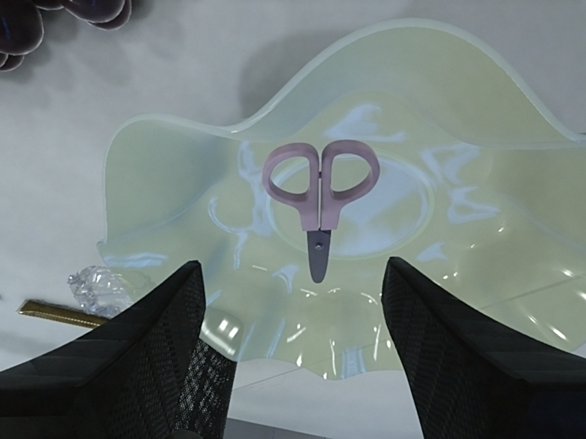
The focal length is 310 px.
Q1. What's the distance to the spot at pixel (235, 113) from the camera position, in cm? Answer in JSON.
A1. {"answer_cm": 13.9}

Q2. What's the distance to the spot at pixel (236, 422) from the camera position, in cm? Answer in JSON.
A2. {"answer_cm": 136.7}

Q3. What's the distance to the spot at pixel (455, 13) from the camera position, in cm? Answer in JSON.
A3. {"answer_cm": 10.3}

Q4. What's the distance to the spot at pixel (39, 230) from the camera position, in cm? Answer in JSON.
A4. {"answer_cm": 22.5}

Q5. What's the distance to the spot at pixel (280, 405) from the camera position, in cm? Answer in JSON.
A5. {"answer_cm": 63.5}

